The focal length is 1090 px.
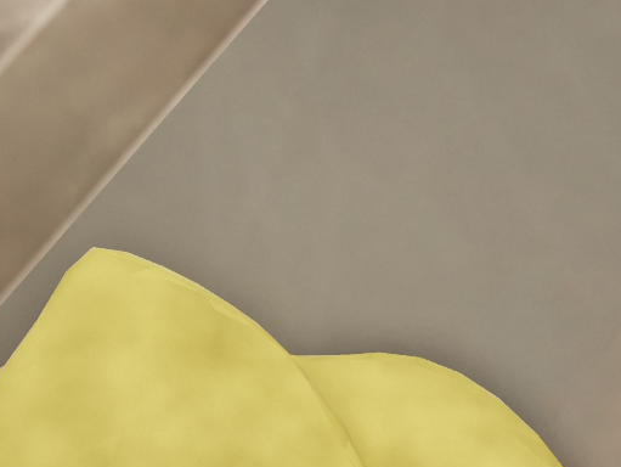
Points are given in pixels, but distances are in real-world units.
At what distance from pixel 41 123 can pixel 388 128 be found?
5.0 cm

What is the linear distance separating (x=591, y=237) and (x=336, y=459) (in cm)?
5.5

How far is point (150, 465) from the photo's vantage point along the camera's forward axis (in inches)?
4.10

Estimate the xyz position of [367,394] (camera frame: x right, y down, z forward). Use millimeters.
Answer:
(6, 18, 125)

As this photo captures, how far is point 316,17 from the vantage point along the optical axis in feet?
0.54

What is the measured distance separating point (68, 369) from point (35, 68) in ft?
0.20

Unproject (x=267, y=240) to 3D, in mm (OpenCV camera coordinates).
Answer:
(-6, 1, 155)

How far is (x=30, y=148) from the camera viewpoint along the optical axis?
0.15 m

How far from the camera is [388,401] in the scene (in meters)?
0.12

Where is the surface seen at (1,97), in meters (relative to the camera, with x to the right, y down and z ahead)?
(-0.044, -0.019, 0.152)

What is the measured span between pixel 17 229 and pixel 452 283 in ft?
0.20

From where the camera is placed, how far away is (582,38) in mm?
160

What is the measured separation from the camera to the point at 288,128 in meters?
0.16

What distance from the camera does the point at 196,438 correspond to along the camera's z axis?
0.359 ft

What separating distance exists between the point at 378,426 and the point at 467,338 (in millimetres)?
31

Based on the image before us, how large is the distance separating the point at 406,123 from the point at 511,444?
55 mm

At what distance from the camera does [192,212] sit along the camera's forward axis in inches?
6.20

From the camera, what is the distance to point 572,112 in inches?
6.16
